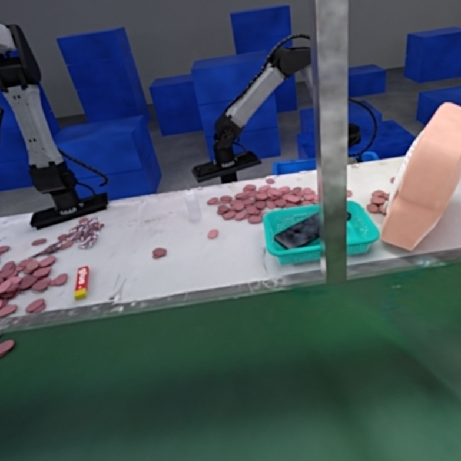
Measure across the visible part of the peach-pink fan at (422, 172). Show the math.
Physical size ≈ 10.4 cm
Edge pixels: (401, 162), (455, 189)
Size in pixels = √((455 − 401)² + (189 − 162)²) = 60 px
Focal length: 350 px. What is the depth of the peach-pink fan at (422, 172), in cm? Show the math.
Depth = focal length × physical size ÷ size in pixels = 350 × 10.4 ÷ 60 = 60.7 cm
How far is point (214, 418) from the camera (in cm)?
45.8
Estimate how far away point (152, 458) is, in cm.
42.7
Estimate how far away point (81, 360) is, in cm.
56.1
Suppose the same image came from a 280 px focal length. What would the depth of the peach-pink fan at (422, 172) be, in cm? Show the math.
Depth = focal length × physical size ÷ size in pixels = 280 × 10.4 ÷ 60 = 48.5 cm
